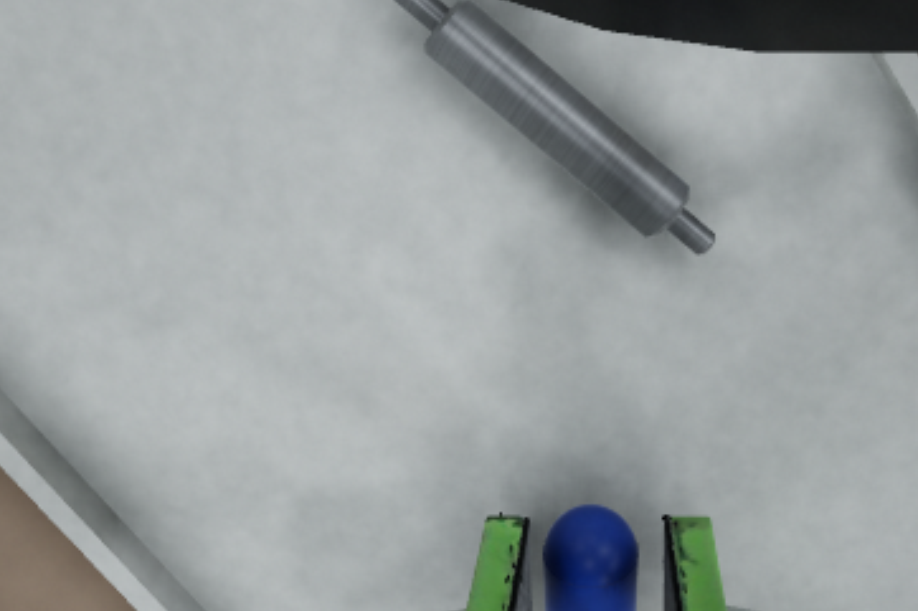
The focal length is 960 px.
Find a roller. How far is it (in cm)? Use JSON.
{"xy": [607, 163], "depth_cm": 16.1}
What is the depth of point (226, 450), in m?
0.189
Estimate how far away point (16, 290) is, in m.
0.180
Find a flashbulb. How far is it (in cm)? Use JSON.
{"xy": [607, 574], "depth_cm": 17.3}
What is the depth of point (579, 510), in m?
0.179
